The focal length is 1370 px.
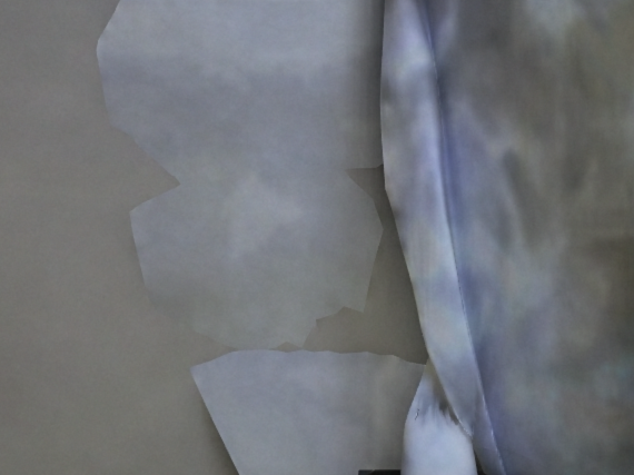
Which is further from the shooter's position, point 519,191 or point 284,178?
point 284,178

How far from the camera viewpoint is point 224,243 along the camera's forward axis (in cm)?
19.6

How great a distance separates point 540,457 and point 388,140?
1.69 inches

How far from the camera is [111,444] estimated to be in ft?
0.686

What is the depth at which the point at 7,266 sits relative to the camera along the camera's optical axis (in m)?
0.201

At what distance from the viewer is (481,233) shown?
164 millimetres

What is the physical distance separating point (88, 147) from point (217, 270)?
0.025 metres

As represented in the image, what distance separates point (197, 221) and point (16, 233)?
0.026 meters

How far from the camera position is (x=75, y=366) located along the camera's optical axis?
8.09 inches

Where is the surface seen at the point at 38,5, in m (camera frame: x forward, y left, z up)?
(0.188, 0.038, 0.032)

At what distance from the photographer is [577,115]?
149mm

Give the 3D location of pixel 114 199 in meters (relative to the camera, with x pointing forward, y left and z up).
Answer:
(0.196, 0.029, 0.005)

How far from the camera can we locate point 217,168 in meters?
0.193

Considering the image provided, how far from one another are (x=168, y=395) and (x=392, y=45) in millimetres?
68

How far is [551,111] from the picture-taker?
0.154 m

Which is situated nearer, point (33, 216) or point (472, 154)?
point (472, 154)

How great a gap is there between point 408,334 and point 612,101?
0.066m

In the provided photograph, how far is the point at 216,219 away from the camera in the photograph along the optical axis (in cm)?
19.5

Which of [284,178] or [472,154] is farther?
[284,178]

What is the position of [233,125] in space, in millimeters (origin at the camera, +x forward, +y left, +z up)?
(190, 12, 16)
